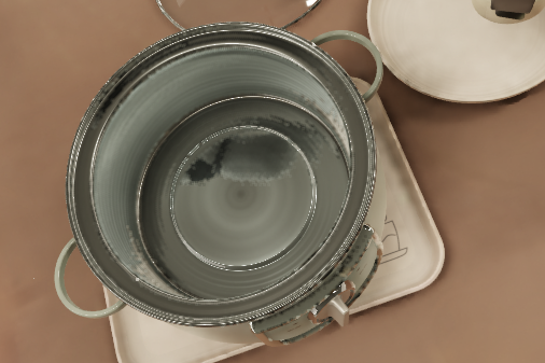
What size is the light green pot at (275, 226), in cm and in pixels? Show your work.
Actual size ≈ 25.2 cm
Edge pixels: (66, 167), (386, 195)
Apparent size = √((386 − 66)² + (195 − 167)²) = 321 px
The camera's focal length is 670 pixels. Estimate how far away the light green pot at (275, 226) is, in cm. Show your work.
Depth = focal length × actual size / apparent size = 670 × 25.2 / 321 = 52.6 cm
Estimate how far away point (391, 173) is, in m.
0.62
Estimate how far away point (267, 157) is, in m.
0.59
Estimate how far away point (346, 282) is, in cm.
49.0
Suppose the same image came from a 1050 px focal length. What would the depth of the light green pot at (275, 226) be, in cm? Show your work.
Depth = focal length × actual size / apparent size = 1050 × 25.2 / 321 = 82.4 cm
